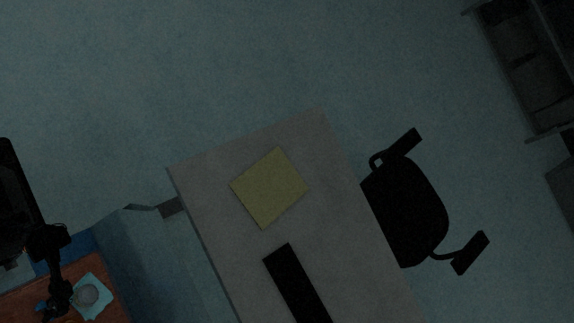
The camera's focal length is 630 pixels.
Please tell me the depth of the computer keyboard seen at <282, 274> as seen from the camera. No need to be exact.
2.3 m
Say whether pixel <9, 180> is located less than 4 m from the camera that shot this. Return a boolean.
true
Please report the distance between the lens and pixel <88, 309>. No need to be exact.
2.0 m
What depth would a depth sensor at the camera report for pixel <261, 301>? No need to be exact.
2.3 m
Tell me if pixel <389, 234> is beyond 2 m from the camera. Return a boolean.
true
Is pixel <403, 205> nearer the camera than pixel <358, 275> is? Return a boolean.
false
